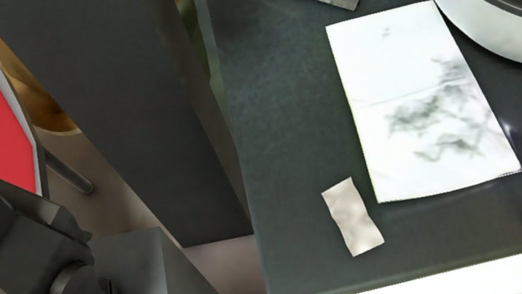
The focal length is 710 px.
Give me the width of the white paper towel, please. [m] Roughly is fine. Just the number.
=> 0.10
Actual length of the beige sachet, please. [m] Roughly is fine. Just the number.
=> 0.06
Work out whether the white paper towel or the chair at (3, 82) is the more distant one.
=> chair
